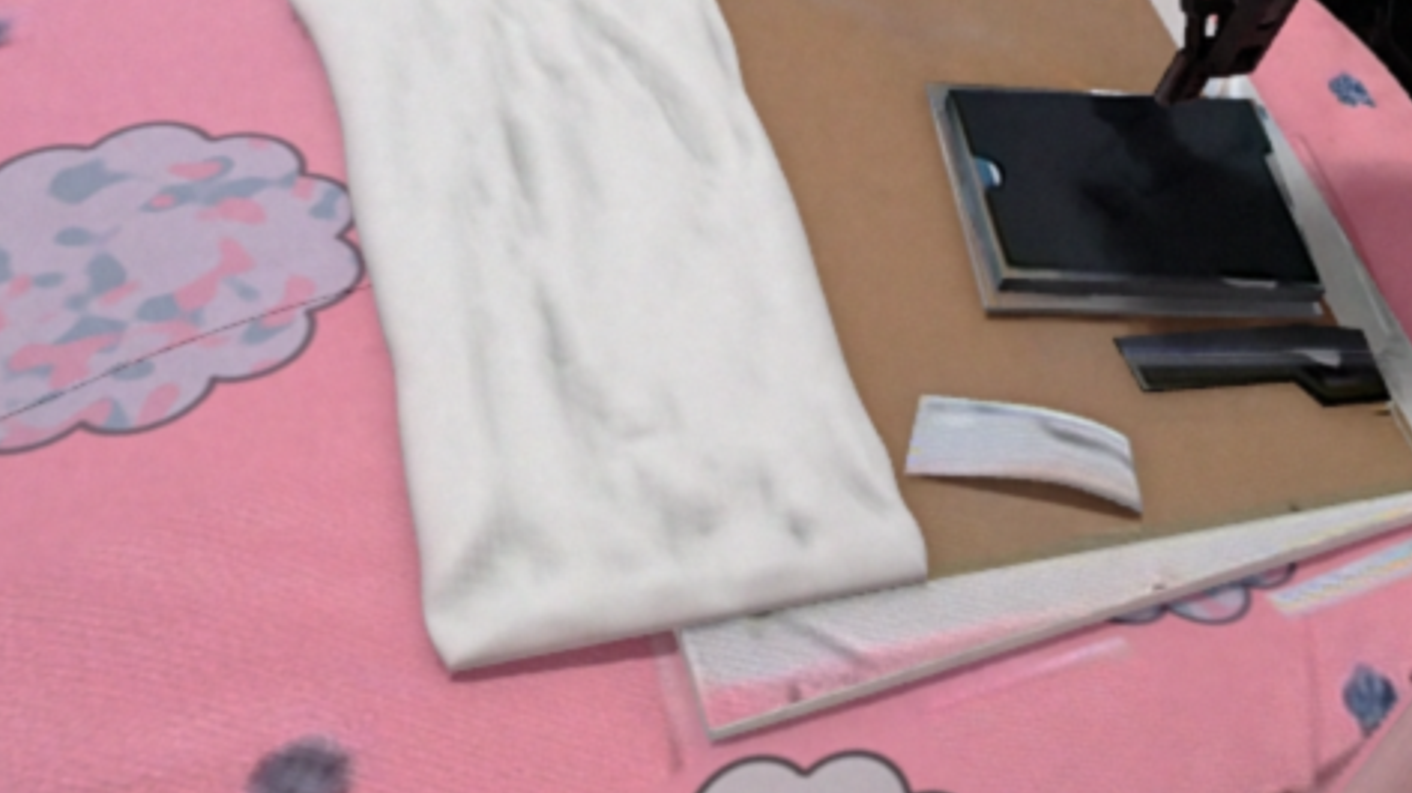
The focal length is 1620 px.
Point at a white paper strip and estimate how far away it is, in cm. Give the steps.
Pixel: (1093, 462)
Edge pixels: (913, 431), (1136, 467)
Apparent size = √((1136 − 913)² + (467 − 431)²) = 226 px
Real size ≈ 11.4 cm
Depth = focal length × real size / apparent size = 1620 × 11.4 / 226 = 81.7 cm
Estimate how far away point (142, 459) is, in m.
0.672
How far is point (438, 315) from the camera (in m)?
0.738
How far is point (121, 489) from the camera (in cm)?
66.3
